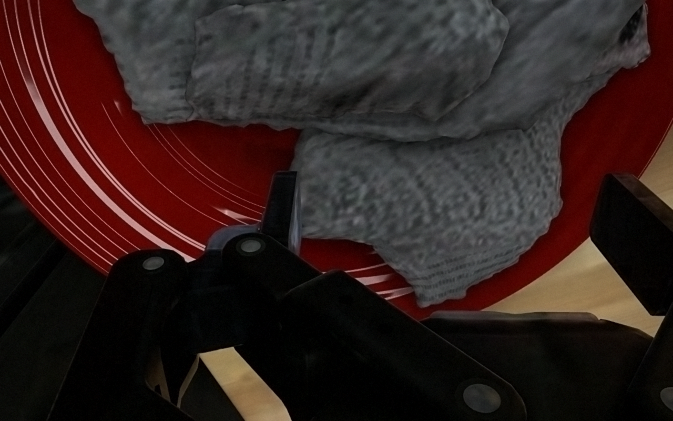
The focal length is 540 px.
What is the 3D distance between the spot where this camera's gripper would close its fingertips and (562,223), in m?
0.083

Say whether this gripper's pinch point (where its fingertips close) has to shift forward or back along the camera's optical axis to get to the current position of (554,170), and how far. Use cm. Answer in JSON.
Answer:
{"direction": "forward", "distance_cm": 3.3}

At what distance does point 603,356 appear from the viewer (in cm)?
8.7

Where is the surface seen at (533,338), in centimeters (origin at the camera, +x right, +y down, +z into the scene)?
(3.3, 2.1, 9.0)

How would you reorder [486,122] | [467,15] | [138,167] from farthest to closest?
[138,167], [486,122], [467,15]

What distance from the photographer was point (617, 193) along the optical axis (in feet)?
0.473

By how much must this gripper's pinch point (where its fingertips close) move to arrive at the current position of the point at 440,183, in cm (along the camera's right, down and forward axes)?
(0.5, 0.0, 2.6)

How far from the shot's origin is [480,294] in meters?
0.235

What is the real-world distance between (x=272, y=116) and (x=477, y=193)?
0.078m

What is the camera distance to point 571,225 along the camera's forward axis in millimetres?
220

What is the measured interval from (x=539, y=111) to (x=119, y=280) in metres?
0.120

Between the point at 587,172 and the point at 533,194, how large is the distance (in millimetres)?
31

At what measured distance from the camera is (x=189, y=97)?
175 millimetres

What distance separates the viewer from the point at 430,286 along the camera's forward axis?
0.215 metres

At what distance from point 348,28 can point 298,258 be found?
6.8cm

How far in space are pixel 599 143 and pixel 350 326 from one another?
6.55 inches

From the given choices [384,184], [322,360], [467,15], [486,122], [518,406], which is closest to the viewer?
[518,406]

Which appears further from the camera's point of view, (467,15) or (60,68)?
(60,68)

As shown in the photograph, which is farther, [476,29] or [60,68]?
[60,68]

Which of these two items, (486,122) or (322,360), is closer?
(322,360)

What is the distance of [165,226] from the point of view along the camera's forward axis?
226 mm

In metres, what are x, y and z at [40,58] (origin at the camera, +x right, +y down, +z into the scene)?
(-0.107, -0.055, 0.193)

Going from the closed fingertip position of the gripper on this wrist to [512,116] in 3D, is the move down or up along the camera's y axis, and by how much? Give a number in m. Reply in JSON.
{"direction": "up", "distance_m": 0.018}

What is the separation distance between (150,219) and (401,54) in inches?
5.31

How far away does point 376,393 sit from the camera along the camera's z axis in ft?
0.263

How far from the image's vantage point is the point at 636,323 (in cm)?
27.3

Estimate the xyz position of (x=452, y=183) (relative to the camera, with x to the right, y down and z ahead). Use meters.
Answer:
(0.041, -0.009, 0.192)
